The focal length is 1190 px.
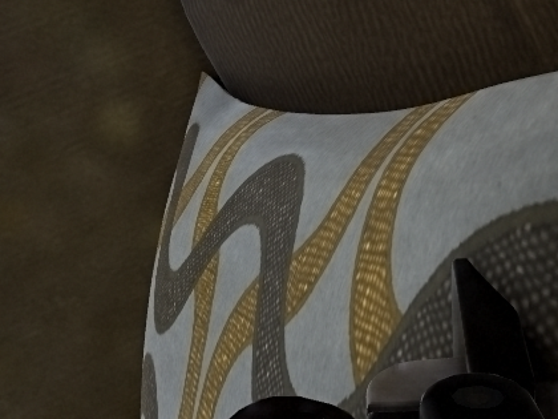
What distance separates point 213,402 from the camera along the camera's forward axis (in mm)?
302

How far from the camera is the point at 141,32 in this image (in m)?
0.564

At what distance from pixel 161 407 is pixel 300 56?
0.154 m

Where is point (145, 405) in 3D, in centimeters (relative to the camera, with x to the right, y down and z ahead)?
(-4.6, 6.8, 41.8)

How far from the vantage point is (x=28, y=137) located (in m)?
0.546

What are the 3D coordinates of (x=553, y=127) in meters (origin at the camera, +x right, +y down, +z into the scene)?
(0.035, -0.011, 0.150)

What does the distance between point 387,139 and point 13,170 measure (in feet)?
1.100

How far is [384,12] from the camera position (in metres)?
0.387

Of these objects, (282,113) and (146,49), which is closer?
(282,113)

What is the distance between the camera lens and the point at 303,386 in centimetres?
23.0

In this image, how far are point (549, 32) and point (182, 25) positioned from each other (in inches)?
11.22

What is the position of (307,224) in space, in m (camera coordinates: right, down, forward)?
(0.006, 0.003, 0.267)

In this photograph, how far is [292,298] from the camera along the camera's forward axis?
0.837 ft

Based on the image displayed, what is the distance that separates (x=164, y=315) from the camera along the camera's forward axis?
401mm

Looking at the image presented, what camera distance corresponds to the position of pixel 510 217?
0.503ft

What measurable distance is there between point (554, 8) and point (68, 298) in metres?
0.327

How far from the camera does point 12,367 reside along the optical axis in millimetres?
572

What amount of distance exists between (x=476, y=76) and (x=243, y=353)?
126mm

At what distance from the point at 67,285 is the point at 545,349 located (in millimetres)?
448
